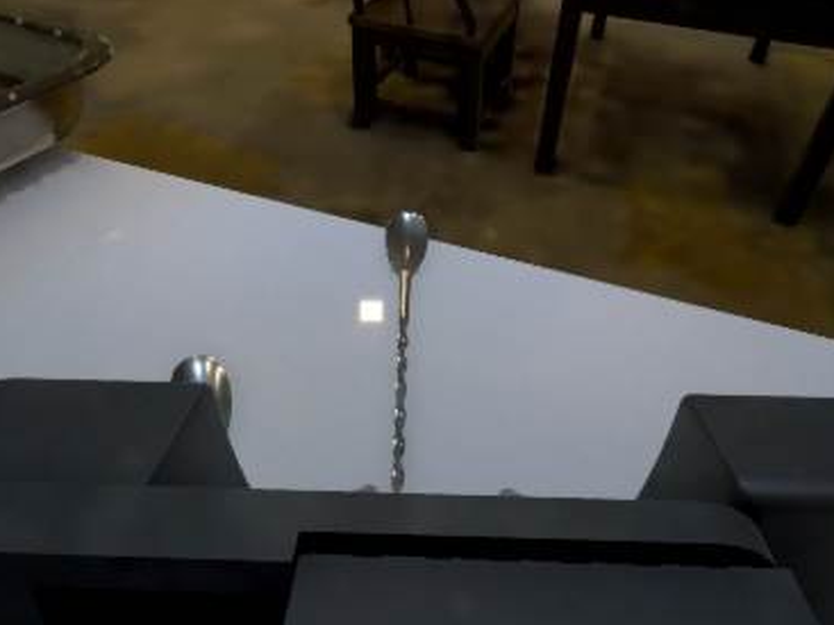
Query: what's the side-to-side gap from the fingers to the spot at column 757, row 360
Result: Right 4.8 inches
Query: In gripper-forward terms, how far away is the silver bar spoon at column 412, row 251 from the tips?
Result: Approximately 5.6 inches
Query: What's the spacing between the jaw tips and the spot at column 426, row 435?
Result: Approximately 2.2 inches
